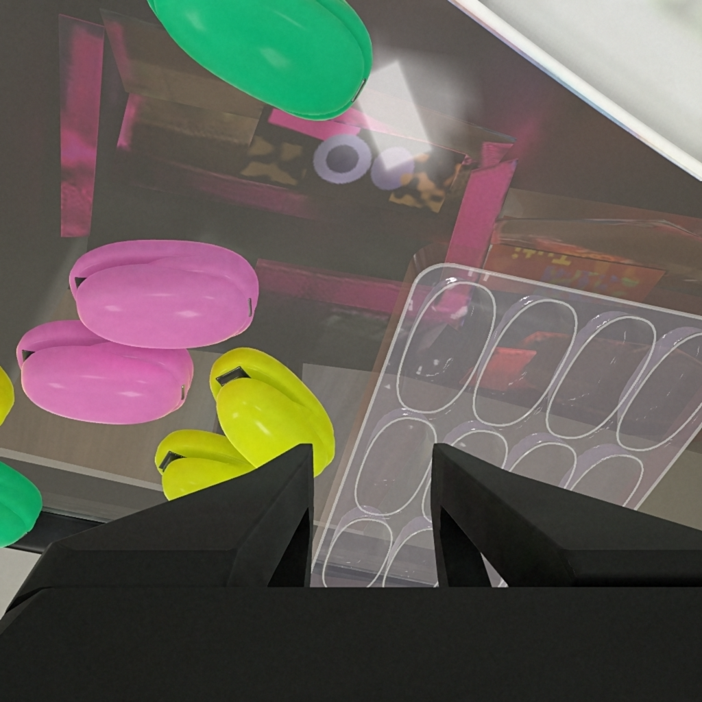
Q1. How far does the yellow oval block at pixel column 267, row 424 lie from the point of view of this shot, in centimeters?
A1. 23.9 cm.

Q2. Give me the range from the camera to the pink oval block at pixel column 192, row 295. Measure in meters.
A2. 0.207 m.

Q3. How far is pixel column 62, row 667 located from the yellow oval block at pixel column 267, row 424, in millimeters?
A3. 185 mm.

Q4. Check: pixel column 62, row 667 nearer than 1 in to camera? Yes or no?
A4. No.

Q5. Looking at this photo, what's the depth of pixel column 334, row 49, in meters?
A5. 0.164 m.

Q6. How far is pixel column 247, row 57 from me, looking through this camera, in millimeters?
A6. 162 mm.

